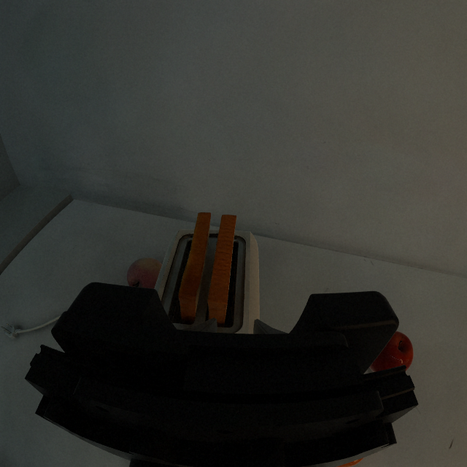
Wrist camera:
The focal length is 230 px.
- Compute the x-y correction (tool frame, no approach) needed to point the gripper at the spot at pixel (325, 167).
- Jog 16.4 cm to the right and 4.0 cm up.
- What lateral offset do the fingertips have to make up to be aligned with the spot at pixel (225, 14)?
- Close to 2.6 cm to the left.
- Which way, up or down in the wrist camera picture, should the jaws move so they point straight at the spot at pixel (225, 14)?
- That's a move up.
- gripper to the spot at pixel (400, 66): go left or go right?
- right
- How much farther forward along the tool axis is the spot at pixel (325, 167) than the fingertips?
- Estimated 32.6 cm.
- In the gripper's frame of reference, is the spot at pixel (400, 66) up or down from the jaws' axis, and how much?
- That's 24.9 cm up, gripper frame.
